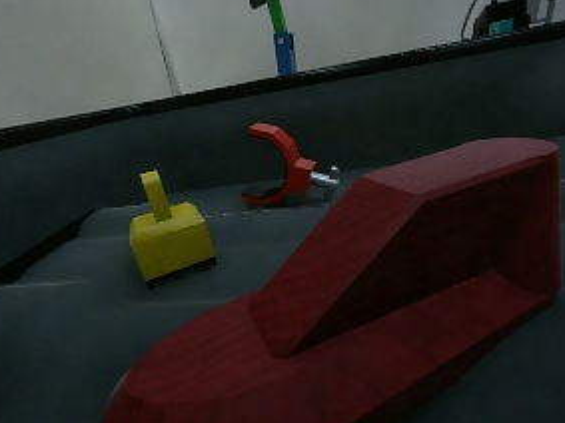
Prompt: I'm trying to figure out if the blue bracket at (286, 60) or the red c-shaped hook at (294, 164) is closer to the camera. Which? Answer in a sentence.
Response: In the depth comparison of the blue bracket at (286, 60) and the red c-shaped hook at (294, 164), the closer one is the red c-shaped hook.

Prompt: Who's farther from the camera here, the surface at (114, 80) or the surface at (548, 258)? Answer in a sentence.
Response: Of the two, the surface at (114, 80) and the surface at (548, 258), the farther is the surface at (114, 80).

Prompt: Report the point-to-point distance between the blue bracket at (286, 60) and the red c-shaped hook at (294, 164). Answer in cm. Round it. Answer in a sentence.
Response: Measured point to point, the blue bracket at (286, 60) and the red c-shaped hook at (294, 164) are 33 cm apart.

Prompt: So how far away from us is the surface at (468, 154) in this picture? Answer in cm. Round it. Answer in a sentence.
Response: Seen from the camera, the surface at (468, 154) lies at a depth of 12 cm.

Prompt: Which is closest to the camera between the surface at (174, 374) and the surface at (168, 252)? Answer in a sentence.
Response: In the comparison between the surface at (174, 374) and the surface at (168, 252), the closer to the camera is the surface at (174, 374).

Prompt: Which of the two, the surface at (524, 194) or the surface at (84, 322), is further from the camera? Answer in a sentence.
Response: When the surface at (524, 194) and the surface at (84, 322) are compared by camera distance, the farther is the surface at (84, 322).

